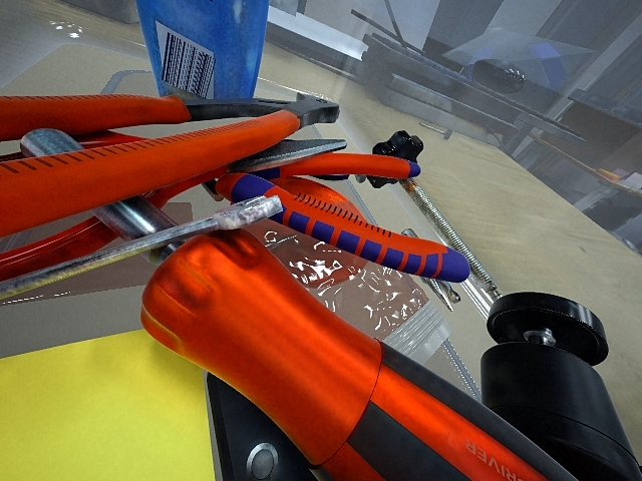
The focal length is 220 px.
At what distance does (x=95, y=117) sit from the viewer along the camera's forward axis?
0.222 feet

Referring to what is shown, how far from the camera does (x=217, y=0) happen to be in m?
0.101

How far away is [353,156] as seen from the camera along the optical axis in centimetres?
11.3

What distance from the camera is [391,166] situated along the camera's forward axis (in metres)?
0.115

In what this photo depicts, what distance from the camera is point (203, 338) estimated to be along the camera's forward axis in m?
0.037

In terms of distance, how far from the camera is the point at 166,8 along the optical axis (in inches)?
3.85

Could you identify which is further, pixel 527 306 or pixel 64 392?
pixel 527 306

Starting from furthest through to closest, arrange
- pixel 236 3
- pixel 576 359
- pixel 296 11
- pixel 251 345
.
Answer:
pixel 296 11 > pixel 236 3 > pixel 576 359 > pixel 251 345

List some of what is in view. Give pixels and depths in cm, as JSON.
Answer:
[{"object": "side cutter", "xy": [243, 185], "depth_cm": 7.5}, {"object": "red handled pliers", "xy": [46, 190], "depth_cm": 3.5}]

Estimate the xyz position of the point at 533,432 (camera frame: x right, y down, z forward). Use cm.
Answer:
(4.9, 4.4, 5.1)

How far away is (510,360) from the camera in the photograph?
0.066 meters

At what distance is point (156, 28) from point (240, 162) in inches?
3.21

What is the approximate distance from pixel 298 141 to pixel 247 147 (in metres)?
0.038

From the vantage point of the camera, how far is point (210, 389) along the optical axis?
0.050m

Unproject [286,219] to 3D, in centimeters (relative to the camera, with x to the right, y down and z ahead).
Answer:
(-1.1, -0.6, 7.0)

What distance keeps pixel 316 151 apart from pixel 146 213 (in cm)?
7.6

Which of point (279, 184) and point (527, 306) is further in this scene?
point (279, 184)
